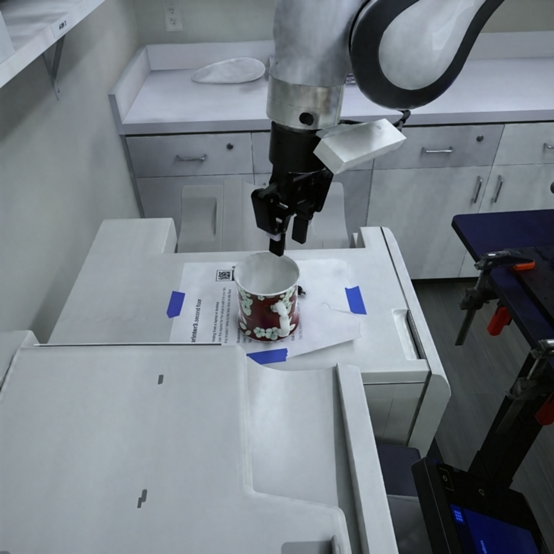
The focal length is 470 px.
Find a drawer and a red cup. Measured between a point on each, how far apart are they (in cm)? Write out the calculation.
Drawer: pixel (208, 152), depth ≈ 170.1 cm
Red cup: pixel (258, 292), depth ≈ 72.2 cm
Difference across the image ≈ 52.2 cm
Depth difference = 170.1 - 72.2 = 97.9 cm
Distance = √(difference across the image² + depth difference²) = √(52.2² + 97.9²) = 110.9 cm
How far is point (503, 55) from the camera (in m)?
2.07
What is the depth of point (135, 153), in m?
1.69
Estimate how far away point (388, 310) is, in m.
0.72
